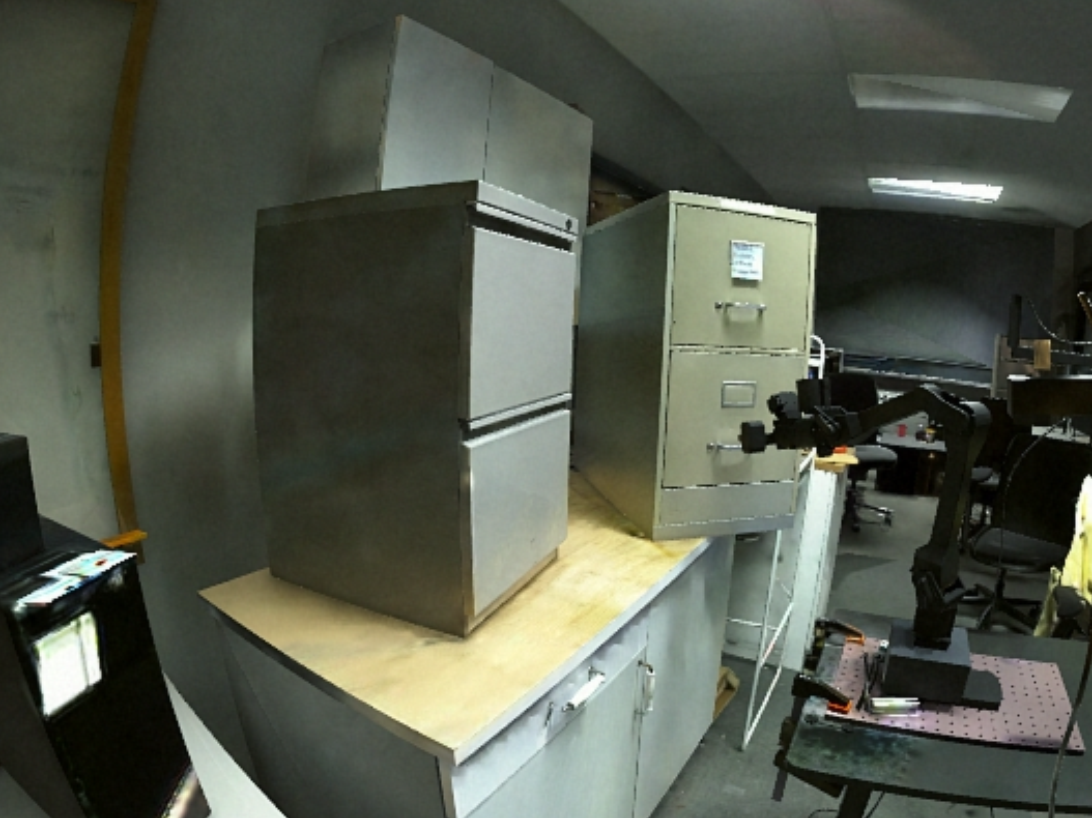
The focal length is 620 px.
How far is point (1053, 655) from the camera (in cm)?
100.9
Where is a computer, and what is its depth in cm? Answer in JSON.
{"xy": [30, 620], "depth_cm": 41.9}
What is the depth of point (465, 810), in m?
0.70
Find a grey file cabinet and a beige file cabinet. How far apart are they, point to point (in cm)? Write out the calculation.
Grey file cabinet: at (463, 415), depth ≈ 84.2 cm
Beige file cabinet: at (668, 295), depth ≈ 128.8 cm
Gap across the image ≈ 40.7 cm
Depth gap = 128.8 − 84.2 = 44.6 cm
Total distance = √(gap across the image² + depth gap²) = √(40.7² + 44.6²) = 60.4 cm
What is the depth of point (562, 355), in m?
1.14
